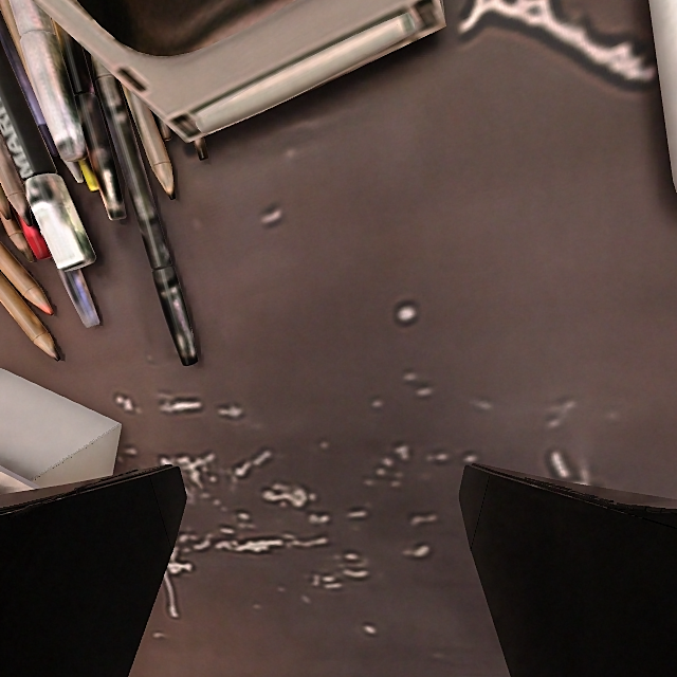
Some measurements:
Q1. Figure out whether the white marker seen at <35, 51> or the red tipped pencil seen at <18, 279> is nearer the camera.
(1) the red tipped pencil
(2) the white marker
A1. (2)

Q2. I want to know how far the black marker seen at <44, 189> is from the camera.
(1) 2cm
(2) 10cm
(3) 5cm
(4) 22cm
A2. (4)

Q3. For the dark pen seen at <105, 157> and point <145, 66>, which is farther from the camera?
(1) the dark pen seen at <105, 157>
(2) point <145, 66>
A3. (1)

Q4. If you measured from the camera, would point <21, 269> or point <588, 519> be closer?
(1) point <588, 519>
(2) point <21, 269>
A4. (1)

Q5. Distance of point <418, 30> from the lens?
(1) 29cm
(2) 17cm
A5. (2)

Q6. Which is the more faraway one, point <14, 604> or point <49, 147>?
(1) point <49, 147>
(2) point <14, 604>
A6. (1)

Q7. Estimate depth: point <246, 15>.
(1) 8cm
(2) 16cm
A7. (2)

